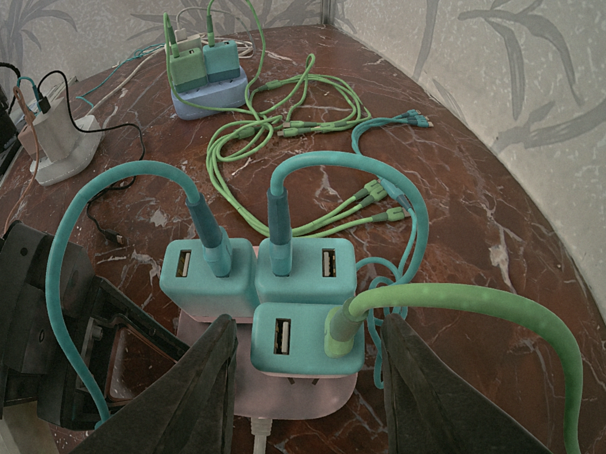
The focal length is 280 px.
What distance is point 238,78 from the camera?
307mm

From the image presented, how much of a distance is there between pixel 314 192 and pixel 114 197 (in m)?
0.199

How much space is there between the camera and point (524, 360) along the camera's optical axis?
14.3 centimetres

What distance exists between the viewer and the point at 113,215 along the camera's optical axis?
222 millimetres

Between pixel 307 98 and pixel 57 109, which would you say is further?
pixel 307 98

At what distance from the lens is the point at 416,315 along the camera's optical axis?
0.171 meters

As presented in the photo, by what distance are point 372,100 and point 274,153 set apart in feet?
0.533

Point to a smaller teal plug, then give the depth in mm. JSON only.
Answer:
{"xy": [273, 338], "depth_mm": 90}

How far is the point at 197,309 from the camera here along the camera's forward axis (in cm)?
11.8

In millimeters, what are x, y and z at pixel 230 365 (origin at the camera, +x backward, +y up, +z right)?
(-90, -50, -26)

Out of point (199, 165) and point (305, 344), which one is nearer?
point (305, 344)

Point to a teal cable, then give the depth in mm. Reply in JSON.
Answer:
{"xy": [384, 174], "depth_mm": 64}

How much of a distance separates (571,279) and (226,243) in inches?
11.75

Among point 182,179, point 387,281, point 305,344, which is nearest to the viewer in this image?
point 182,179

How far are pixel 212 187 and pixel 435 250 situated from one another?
19.5 centimetres

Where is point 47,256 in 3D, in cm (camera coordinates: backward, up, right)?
(-6.3, -1.0, -8.3)

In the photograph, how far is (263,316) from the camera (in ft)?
0.310

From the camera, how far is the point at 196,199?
75mm

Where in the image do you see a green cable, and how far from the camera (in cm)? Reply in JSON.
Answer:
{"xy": [526, 311], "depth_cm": 2.5}

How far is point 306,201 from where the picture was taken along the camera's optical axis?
8.97 inches
